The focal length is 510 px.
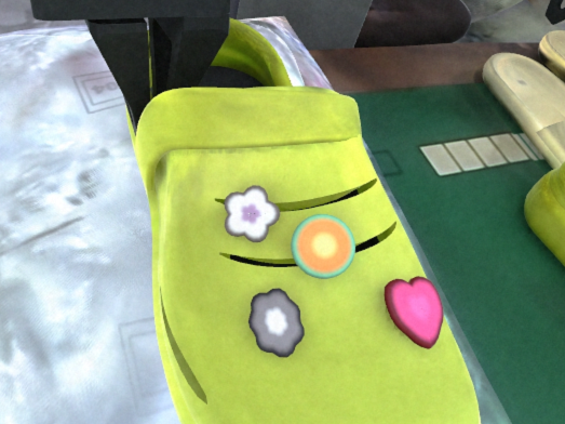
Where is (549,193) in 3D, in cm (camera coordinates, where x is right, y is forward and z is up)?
(23.4, 45.7, 1.7)

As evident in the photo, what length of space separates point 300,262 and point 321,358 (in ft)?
0.107

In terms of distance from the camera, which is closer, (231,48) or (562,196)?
(231,48)

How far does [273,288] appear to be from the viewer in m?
0.175

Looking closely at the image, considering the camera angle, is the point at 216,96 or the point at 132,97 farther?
the point at 132,97

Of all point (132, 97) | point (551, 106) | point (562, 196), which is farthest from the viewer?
point (551, 106)

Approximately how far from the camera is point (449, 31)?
1.236 metres

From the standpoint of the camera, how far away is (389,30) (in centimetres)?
116.0

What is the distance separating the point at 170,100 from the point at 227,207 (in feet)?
0.157

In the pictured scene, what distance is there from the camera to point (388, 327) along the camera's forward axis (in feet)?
0.578

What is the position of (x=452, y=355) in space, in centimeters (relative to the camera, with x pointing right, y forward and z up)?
(6.0, 18.2, -5.1)

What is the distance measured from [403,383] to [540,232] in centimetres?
36.4

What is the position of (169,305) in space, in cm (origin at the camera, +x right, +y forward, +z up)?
(-4.2, 18.6, -3.5)

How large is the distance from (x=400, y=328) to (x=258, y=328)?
0.048m

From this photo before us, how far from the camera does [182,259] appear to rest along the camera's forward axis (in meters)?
0.183

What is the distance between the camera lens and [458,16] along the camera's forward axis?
49.93 inches

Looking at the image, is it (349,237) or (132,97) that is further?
(132,97)

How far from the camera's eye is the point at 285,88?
17.9cm

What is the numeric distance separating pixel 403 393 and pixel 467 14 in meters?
1.317

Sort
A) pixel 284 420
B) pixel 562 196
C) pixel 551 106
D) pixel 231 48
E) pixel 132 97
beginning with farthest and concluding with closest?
pixel 551 106 > pixel 562 196 > pixel 231 48 > pixel 132 97 > pixel 284 420

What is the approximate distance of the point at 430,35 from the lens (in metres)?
1.206

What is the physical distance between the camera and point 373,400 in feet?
0.540

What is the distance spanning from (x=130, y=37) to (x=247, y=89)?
50 mm
